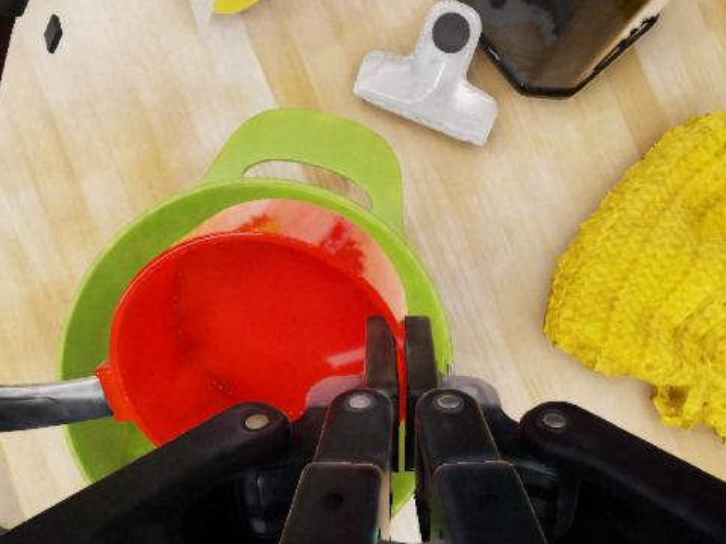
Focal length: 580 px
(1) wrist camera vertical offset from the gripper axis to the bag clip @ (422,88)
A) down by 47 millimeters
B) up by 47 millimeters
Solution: B) up by 47 millimeters
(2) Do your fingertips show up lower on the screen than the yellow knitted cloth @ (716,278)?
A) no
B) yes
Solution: B) yes
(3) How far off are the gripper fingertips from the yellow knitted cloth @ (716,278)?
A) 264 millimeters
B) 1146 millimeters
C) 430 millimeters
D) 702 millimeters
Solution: A) 264 millimeters
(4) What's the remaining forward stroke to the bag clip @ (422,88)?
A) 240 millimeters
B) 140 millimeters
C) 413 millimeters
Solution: A) 240 millimeters
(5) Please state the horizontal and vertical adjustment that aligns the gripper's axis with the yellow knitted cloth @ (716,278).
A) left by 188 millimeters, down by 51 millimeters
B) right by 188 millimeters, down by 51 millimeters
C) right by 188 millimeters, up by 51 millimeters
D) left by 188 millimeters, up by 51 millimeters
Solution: B) right by 188 millimeters, down by 51 millimeters
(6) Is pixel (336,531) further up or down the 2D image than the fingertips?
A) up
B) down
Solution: B) down
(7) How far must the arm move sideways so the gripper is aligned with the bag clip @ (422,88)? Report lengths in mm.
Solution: right by 19 millimeters
